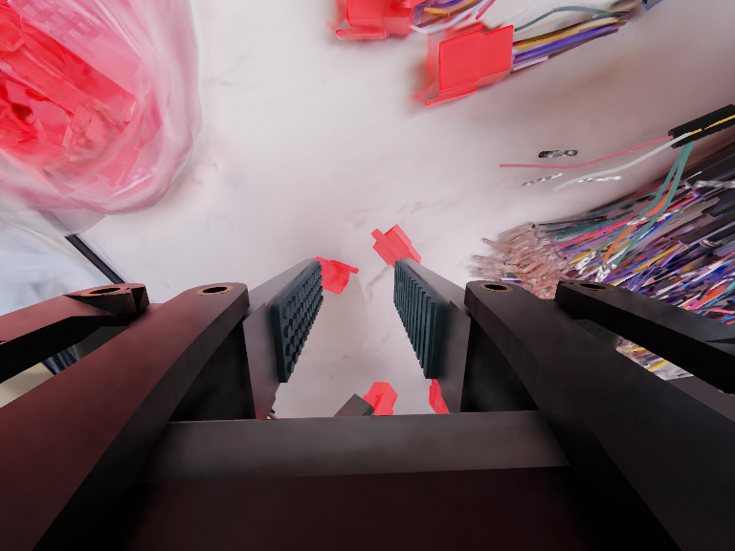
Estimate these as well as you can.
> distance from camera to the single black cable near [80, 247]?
I'd say 9.3 inches.
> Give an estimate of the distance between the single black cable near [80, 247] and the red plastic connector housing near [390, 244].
Around 12.9 inches, point to point.
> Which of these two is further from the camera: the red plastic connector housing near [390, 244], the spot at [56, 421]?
The red plastic connector housing near [390, 244] is the farther one.
